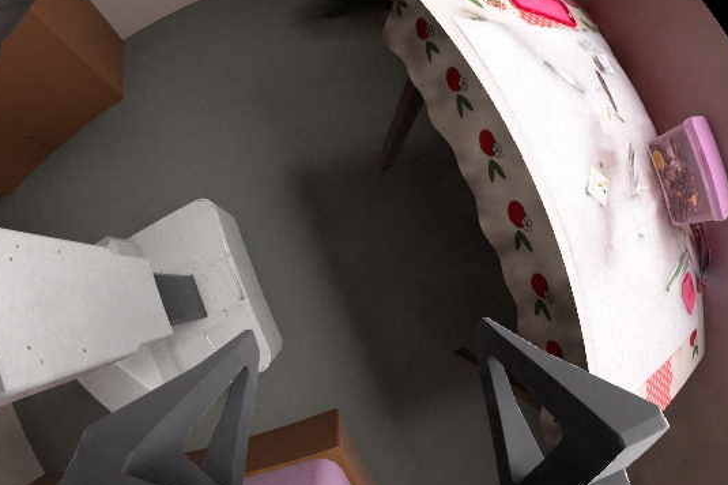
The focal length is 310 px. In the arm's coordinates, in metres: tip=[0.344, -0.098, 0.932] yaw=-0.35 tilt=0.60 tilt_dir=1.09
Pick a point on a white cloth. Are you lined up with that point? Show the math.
White cloth: pixel (535, 96)
Going straight down, the gripper lands at: (337, 290)
Error right in the picture ~ 0.271 m
Error up in the picture ~ 0.267 m
Picture right, in the arm's axes = (cos(yaw), sin(yaw)) = (cos(-0.35), sin(-0.35)) = (0.939, -0.343)
Picture up, in the arm's axes = (-sin(yaw), cos(yaw)) = (0.343, 0.939)
Move = error right * picture right + error up * picture up = 0.271 * (0.939, -0.343) + 0.267 * (0.343, 0.939) = (0.346, 0.158) m
Target = tip + move = (0.344, -0.098) + (0.346, 0.158) = (0.690, 0.060) m
Length of the move = sqrt(0.346**2 + 0.158**2) = 0.380 m
Lined up (within 0.02 m)? 0.380 >= 0.02, so no
